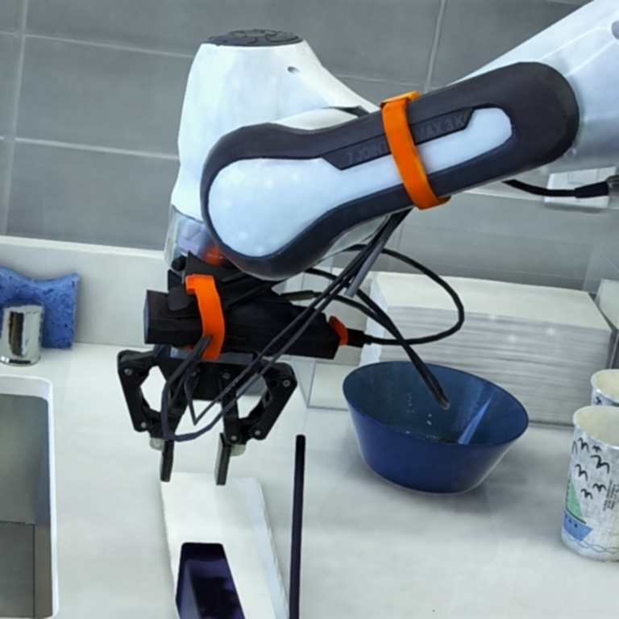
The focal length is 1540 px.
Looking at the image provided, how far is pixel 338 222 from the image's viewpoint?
948mm

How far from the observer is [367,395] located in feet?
4.840

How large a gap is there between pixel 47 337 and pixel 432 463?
0.430 m

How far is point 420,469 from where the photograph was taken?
4.506 ft

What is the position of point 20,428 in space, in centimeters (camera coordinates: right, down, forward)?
(-28.3, 11.7, 150.9)

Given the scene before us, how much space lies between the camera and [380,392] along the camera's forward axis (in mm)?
1487

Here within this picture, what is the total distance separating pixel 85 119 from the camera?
1.511 metres

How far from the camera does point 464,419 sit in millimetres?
1494

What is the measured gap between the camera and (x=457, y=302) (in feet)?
3.879

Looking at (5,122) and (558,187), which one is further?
(558,187)

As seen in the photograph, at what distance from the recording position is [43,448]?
150.8 centimetres

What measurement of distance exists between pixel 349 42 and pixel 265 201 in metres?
0.607

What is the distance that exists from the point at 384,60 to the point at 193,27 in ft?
0.637

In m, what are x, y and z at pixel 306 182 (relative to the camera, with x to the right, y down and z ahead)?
(-0.002, -0.078, 0.947)

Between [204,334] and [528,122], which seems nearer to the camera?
[528,122]

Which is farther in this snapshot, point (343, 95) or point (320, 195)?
point (343, 95)

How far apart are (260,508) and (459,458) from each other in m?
0.185
